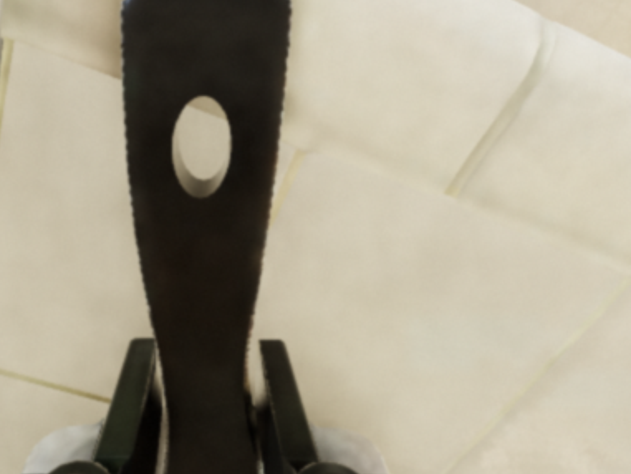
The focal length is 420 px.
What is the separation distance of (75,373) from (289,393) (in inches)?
3.69

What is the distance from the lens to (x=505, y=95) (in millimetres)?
123

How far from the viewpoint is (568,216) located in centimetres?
14.3

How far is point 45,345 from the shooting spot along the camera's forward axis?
0.400ft

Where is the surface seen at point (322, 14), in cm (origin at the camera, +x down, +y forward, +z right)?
(-5.0, 10.5, -0.1)

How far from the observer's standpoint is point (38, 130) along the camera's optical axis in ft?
0.326

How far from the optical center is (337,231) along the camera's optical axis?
0.129 meters

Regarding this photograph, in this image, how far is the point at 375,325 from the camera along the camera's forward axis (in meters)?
0.146

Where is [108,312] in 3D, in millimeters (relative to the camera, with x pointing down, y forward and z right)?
(25, 123, -68)

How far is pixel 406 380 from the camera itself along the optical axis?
0.518 feet

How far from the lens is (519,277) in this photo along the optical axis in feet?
0.489

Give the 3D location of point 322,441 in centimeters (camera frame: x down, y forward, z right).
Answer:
(3.7, 7.5, 0.0)

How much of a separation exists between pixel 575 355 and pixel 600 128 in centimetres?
7.8

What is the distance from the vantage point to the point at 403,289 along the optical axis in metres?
0.142
